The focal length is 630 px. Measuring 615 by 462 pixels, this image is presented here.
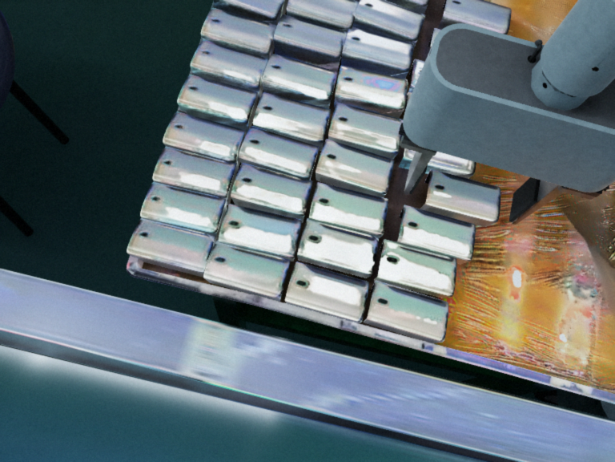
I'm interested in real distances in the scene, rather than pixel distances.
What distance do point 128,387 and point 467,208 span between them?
323mm

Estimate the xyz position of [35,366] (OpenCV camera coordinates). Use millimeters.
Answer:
(-223, 111, 517)

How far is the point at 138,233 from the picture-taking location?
1.696ft

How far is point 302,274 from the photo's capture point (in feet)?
1.704

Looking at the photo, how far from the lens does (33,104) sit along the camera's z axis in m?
1.219

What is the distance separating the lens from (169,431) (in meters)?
0.510

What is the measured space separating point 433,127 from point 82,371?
1.119ft

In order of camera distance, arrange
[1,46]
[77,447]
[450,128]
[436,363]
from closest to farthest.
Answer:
[450,128] → [77,447] → [436,363] → [1,46]

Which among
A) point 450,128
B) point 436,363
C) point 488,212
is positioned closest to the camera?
point 450,128

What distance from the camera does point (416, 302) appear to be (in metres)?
0.519

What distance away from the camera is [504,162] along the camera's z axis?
441 millimetres

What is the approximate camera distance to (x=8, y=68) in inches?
37.95

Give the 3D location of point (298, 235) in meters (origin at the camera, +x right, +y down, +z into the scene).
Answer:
(-0.008, 0.004, 0.528)

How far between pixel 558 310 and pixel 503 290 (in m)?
0.052

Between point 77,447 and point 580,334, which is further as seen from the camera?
point 580,334

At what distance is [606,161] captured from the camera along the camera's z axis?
15.93 inches

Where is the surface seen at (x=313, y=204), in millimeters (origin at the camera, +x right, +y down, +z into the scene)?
(5, -23, 536)

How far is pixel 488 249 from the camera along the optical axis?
1.878ft

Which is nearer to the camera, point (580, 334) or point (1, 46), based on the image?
point (580, 334)

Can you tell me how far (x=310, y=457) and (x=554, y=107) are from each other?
1.069ft

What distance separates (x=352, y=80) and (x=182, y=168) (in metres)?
0.176

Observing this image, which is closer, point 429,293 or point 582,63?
point 582,63

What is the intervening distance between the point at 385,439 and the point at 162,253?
23.9cm
